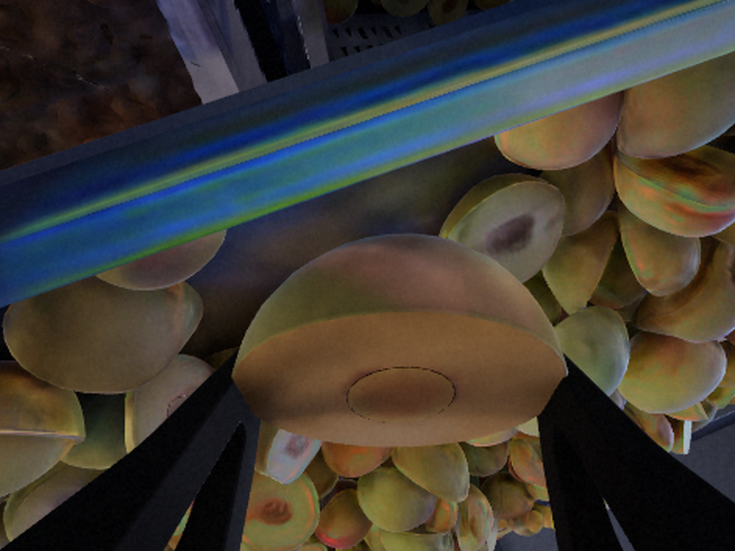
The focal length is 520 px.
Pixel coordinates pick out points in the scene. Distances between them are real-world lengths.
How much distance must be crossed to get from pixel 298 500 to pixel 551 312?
0.734 ft

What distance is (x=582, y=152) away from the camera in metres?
0.191

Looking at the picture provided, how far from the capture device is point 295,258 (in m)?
0.239

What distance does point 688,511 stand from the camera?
0.202 ft

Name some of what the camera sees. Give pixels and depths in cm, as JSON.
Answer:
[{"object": "peach", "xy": [495, 366], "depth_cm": 8.9}]

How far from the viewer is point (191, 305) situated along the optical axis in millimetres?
227

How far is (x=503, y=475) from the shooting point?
1.613ft

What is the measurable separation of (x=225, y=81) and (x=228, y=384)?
25.9cm

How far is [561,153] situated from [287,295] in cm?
14.4

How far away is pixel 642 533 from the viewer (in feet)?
0.215

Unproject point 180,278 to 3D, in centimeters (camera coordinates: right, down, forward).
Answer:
(-6.5, 0.1, 18.7)

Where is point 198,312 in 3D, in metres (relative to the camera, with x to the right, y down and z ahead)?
(-0.074, 0.017, 0.236)

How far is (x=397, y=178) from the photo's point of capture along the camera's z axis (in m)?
0.217

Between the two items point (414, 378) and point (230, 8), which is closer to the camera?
point (414, 378)

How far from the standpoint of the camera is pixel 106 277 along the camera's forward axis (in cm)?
17.8

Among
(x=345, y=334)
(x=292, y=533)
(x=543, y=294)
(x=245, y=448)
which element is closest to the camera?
(x=345, y=334)

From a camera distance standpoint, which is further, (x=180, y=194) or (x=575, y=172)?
(x=575, y=172)

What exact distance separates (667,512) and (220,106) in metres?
0.150
